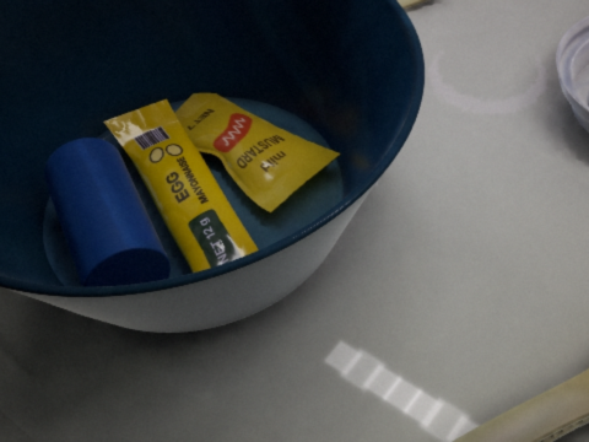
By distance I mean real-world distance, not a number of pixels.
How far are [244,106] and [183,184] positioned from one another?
0.193 ft

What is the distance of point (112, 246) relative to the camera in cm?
25.1

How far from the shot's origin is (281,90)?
0.324 m

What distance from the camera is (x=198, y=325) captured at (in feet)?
0.832

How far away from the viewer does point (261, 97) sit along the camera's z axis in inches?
13.00

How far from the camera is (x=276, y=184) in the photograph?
293mm

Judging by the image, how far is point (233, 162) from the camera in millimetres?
303

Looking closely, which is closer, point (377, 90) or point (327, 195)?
point (377, 90)

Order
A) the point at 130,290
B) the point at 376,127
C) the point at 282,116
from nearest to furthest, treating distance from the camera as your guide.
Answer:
the point at 130,290 < the point at 376,127 < the point at 282,116

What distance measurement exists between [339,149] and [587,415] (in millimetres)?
137

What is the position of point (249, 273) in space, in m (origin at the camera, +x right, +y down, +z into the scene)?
(-0.012, 0.014, 0.208)

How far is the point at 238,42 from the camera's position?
0.324 metres

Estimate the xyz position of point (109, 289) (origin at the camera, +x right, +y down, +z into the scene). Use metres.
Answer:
(-0.047, 0.017, 0.197)

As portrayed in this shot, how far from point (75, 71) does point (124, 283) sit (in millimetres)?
104

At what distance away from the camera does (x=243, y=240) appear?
27.6 cm

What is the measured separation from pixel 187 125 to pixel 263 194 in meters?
0.055

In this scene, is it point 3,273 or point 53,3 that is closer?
point 3,273
